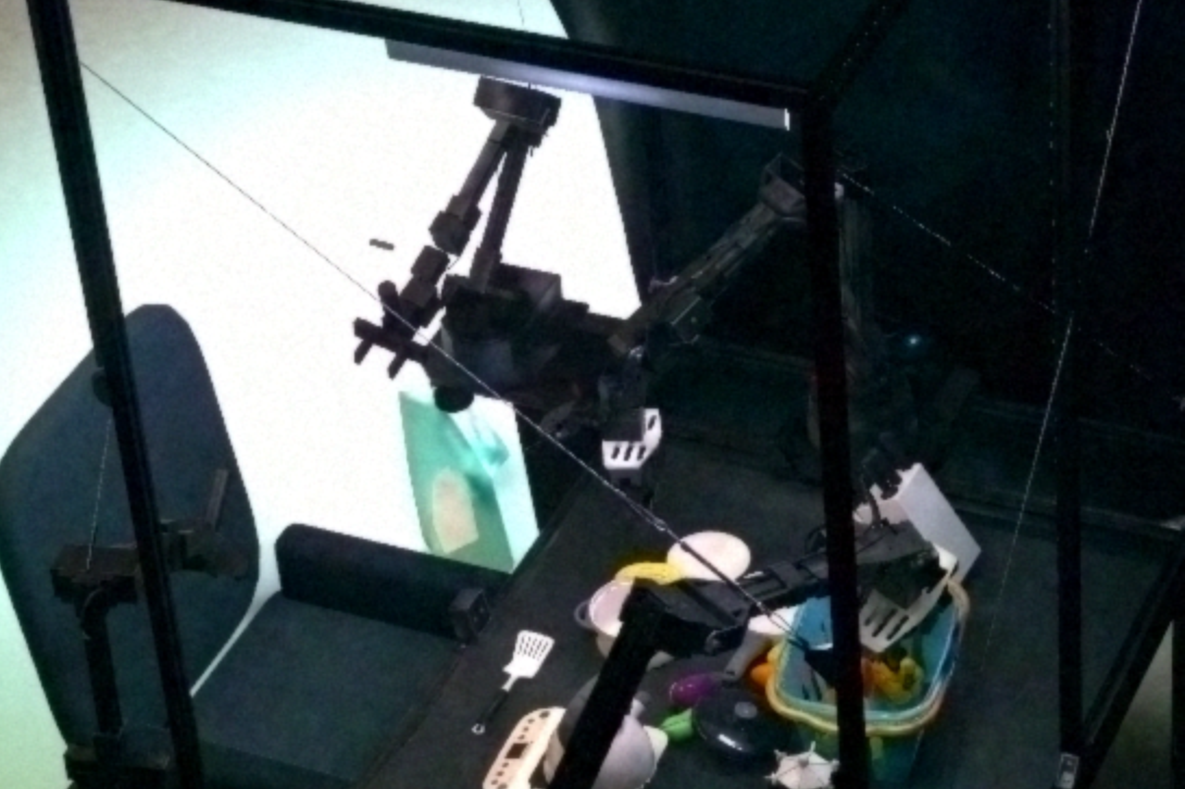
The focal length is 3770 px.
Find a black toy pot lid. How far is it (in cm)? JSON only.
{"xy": [725, 731], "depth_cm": 426.9}
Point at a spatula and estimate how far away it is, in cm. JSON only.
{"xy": [522, 661], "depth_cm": 443.8}
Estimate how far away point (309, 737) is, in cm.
469.6
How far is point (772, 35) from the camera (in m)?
4.578
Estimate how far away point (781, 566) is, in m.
3.990
